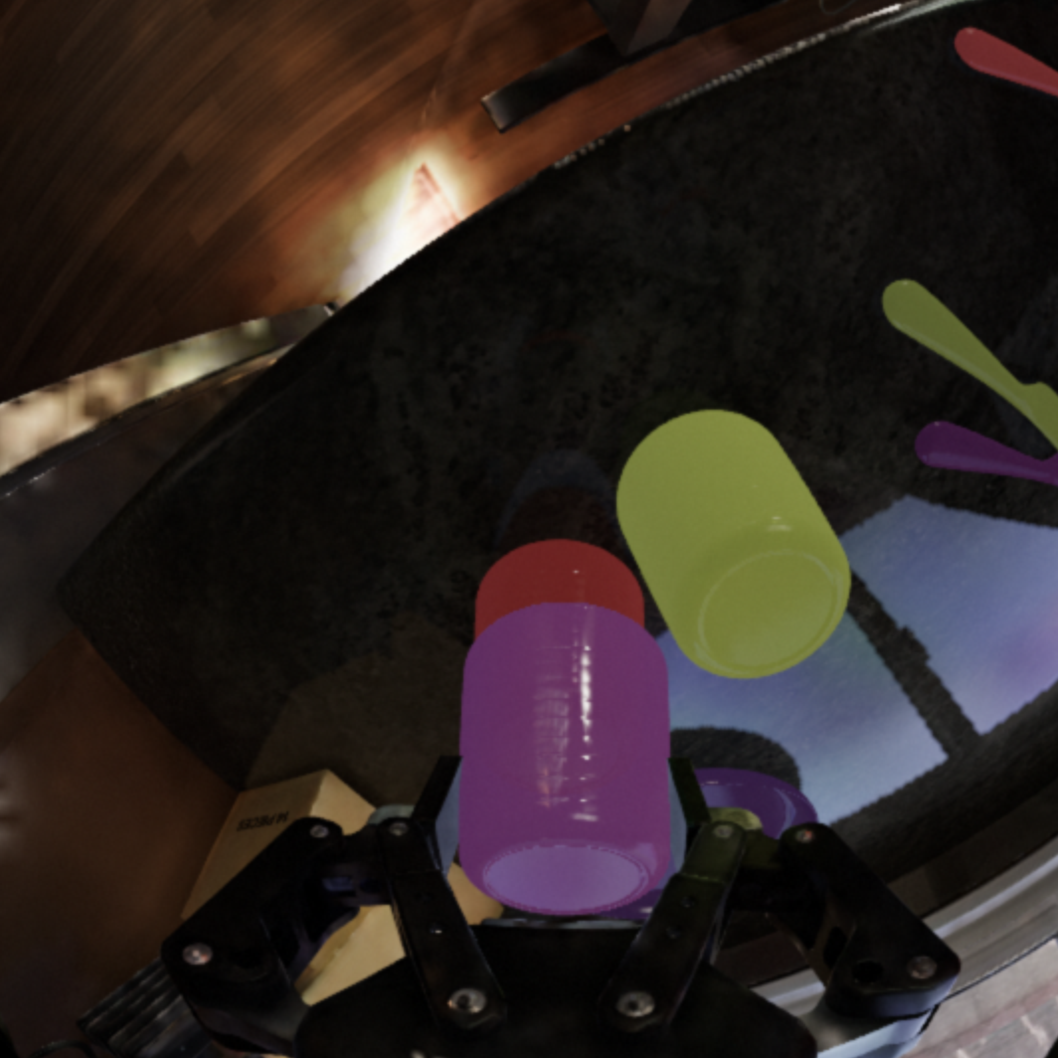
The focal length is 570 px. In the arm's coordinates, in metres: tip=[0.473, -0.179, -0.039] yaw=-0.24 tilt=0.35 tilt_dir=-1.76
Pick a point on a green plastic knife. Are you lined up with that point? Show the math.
Green plastic knife: at (967, 352)
Going straight down, the gripper lands at: (564, 747)
Offset right in the picture ≈ 0.175 m
Offset up in the picture ≈ 0.120 m
Picture right, in the arm's axes = (cos(yaw), sin(yaw)) = (cos(-0.24), sin(-0.24)) = (0.971, -0.238)
Picture up, in the arm's axes = (-sin(yaw), cos(yaw)) = (0.238, 0.971)
Move = offset right × picture right + offset up × picture up = 0.175 × (0.971, -0.238) + 0.120 × (0.238, 0.971) = (0.198, 0.075) m
Goal = tip + move = (0.473, -0.179) + (0.198, 0.075) = (0.671, -0.104) m
Length of the move = √(0.198² + 0.075²) = 0.212 m
Lined up (within 0.02 m)? 0.212 ≥ 0.02, so no
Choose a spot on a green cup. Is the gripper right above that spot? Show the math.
Green cup: at (710, 496)
Going straight down, the gripper lands at: (564, 747)
Offset right in the picture ≈ 0.044 m
Offset up in the picture ≈ 0.080 m
Picture right, in the arm's axes = (cos(yaw), sin(yaw)) = (cos(-0.24), sin(-0.24)) = (0.971, -0.238)
Picture up, in the arm's axes = (-sin(yaw), cos(yaw)) = (0.238, 0.971)
Move = offset right × picture right + offset up × picture up = 0.044 × (0.971, -0.238) + 0.080 × (0.238, 0.971) = (0.062, 0.067) m
Goal = tip + move = (0.473, -0.179) + (0.062, 0.067) = (0.535, -0.112) m
Length of the move = √(0.062² + 0.067²) = 0.091 m
Lined up (within 0.02 m)? 0.091 ≥ 0.02, so no
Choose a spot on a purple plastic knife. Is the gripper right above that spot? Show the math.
Purple plastic knife: at (953, 438)
Going straight down, the gripper lands at: (564, 747)
Offset right in the picture ≈ 0.176 m
Offset up in the picture ≈ 0.080 m
Picture right, in the arm's axes = (cos(yaw), sin(yaw)) = (cos(-0.24), sin(-0.24)) = (0.971, -0.238)
Picture up, in the arm's axes = (-sin(yaw), cos(yaw)) = (0.238, 0.971)
Move = offset right × picture right + offset up × picture up = 0.176 × (0.971, -0.238) + 0.080 × (0.238, 0.971) = (0.190, 0.036) m
Goal = tip + move = (0.473, -0.179) + (0.190, 0.036) = (0.663, -0.143) m
Length of the move = √(0.190² + 0.036²) = 0.193 m
Lined up (within 0.02 m)? 0.193 ≥ 0.02, so no
